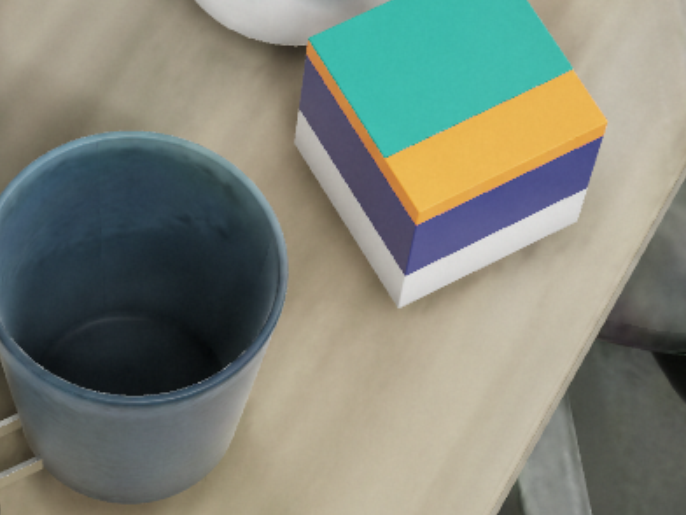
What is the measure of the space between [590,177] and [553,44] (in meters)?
0.060

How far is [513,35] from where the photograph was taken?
81.9 cm

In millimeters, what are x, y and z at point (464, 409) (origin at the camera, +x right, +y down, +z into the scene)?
(32, 39, 833)

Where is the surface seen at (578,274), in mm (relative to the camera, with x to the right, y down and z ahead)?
(63, 4, 853)

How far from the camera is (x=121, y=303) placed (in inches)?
32.65

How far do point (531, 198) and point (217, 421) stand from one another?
0.362 feet

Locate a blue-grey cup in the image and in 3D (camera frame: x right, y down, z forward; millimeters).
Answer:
(123,386), at (-57, 33, 825)

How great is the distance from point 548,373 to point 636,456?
790mm

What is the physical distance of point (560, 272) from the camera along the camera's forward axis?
0.853 m

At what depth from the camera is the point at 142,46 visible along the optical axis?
2.868ft

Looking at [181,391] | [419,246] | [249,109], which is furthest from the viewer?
[249,109]

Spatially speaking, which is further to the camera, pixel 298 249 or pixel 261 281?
pixel 298 249

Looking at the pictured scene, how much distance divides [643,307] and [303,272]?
0.261m

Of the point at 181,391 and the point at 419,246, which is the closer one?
the point at 181,391

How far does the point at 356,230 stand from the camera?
847mm

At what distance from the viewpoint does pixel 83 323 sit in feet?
2.725

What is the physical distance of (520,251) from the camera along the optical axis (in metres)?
0.855

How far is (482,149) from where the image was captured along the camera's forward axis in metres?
0.804
